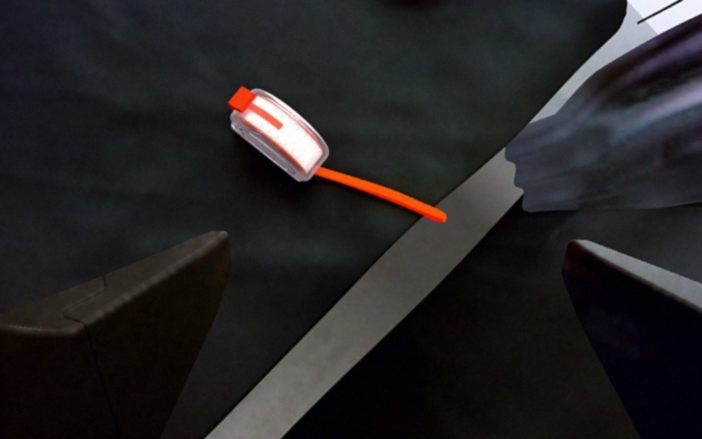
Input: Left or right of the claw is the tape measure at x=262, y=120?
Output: left
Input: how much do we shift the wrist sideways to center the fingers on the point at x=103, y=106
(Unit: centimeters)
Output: 17.9 cm left
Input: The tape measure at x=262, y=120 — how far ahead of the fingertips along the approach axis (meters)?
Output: ~0.136 m
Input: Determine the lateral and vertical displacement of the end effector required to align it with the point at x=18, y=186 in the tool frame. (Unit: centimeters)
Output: 22.6 cm left; 3.9 cm down
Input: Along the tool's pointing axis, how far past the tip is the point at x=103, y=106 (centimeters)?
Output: ~17.8 cm
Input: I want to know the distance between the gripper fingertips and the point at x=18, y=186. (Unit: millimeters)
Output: ~272 mm
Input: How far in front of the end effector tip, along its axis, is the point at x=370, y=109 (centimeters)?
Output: ~21.1 cm
